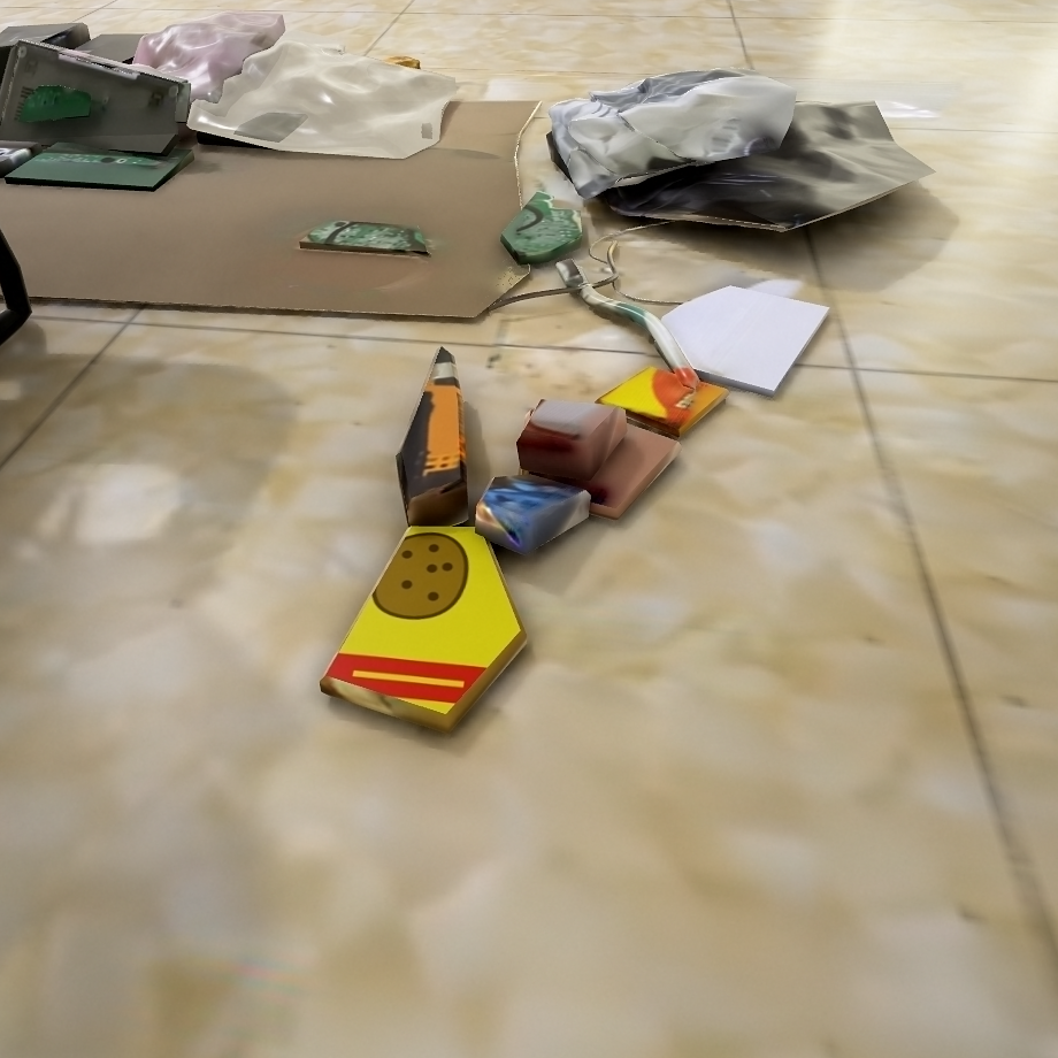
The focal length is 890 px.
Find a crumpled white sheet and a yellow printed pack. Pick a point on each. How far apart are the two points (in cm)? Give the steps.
Crumpled white sheet: at (712, 122), depth ~ 70.2 cm
Yellow printed pack: at (429, 591), depth ~ 40.4 cm
Offset in the image plane ~ 40.2 cm
Depth offset = 70.2 - 40.4 = 29.8 cm
Distance = sqrt(offset in the image plane**2 + depth offset**2) = sqrt(40.2**2 + 29.8**2) = 50.0 cm
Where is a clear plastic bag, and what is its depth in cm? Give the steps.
Pixel: (273, 114)
Edge pixels: (223, 85), (448, 102)
Span in pixels = sqrt((448 - 223)**2 + (102 - 85)**2) = 226 px
True span ~ 23.5 cm
Depth = focal length * true span / span in pixels = 890 * 23.5 / 226 = 92.5 cm
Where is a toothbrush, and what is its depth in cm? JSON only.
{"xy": [621, 309], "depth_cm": 60.6}
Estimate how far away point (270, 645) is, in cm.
39.8
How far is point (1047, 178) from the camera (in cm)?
79.8
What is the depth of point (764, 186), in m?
0.701
